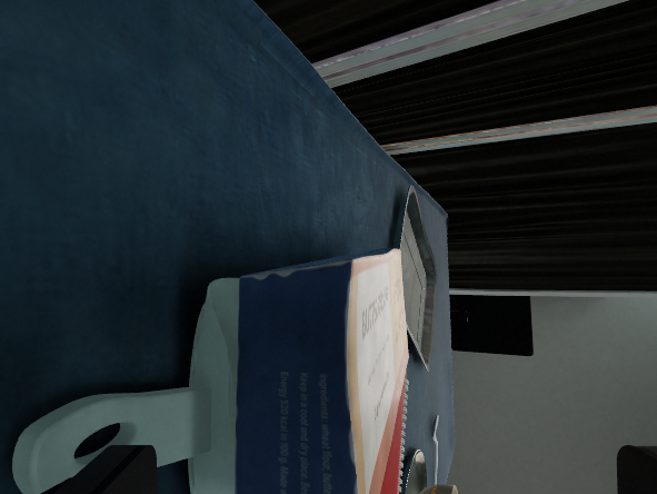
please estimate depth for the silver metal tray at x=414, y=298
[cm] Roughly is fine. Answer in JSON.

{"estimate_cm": 57}

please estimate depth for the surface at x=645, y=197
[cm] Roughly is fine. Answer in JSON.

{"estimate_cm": 84}

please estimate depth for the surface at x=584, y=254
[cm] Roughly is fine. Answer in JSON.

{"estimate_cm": 97}

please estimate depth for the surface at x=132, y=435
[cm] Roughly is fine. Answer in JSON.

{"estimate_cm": 12}

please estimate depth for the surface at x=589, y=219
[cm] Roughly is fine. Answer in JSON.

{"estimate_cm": 92}

